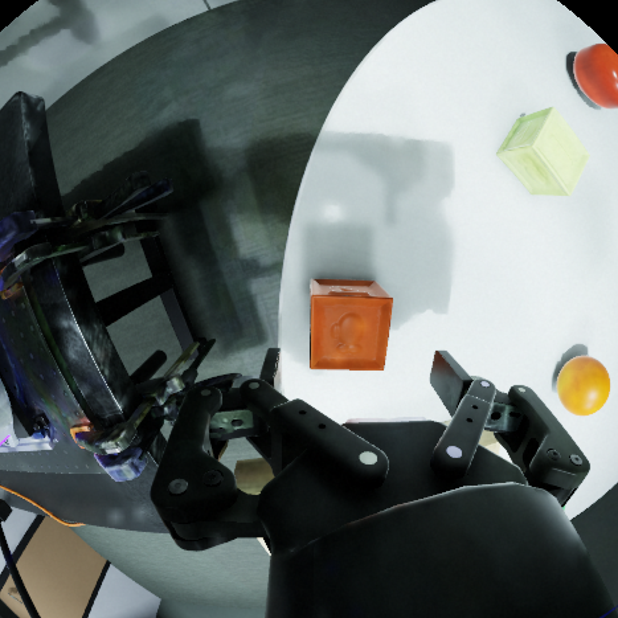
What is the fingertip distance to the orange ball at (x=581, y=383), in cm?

27.1

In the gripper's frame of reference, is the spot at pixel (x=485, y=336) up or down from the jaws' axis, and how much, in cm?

1.9 down

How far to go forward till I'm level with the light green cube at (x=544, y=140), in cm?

2.9

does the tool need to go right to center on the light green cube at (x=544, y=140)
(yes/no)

yes

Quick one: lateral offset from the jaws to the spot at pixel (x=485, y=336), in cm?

14.5 to the right

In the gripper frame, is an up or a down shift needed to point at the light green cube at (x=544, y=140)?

up

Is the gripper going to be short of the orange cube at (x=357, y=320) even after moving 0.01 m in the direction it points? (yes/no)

yes

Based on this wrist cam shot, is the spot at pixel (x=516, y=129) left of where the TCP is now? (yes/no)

no

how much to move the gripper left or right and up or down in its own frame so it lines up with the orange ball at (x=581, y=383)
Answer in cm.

26.5 to the right and 4.7 down

